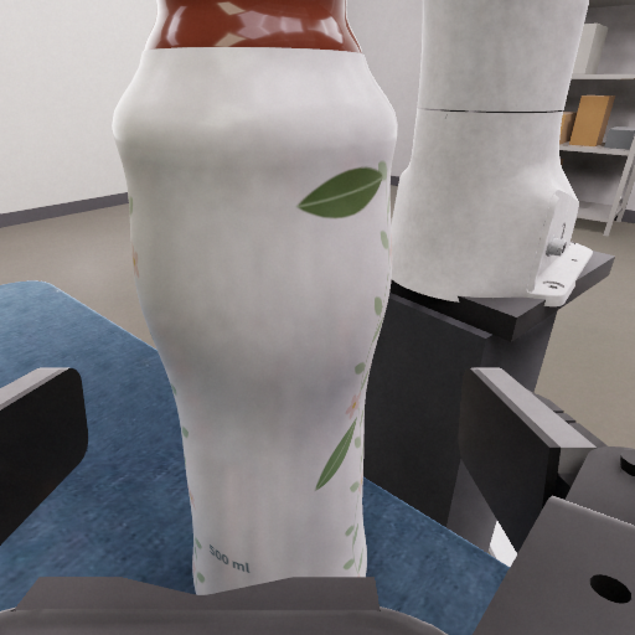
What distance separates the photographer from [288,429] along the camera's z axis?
0.10 metres

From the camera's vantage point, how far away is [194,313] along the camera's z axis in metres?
0.09

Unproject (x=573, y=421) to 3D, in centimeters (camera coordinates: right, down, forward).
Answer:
(4.6, 1.8, 7.9)

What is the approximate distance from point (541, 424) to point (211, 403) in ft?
0.21

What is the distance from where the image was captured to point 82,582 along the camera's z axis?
0.133 feet

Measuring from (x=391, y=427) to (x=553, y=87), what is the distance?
1.061 feet

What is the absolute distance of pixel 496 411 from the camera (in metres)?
0.08

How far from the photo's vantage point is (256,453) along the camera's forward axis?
10.5cm

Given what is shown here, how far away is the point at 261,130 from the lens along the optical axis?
0.07m

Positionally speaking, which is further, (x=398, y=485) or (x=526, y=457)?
(x=398, y=485)

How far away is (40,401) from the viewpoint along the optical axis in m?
0.09

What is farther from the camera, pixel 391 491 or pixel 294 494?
pixel 391 491

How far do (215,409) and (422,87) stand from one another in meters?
0.33

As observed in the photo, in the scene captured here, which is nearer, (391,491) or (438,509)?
(438,509)

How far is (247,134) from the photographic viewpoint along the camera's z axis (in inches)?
2.76

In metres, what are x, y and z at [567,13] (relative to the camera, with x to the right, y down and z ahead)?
(0.161, -0.196, 0.286)

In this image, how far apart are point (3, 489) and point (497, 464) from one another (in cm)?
8.5

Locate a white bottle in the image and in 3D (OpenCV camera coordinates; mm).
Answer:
(223, 195), at (-16, -21, 75)
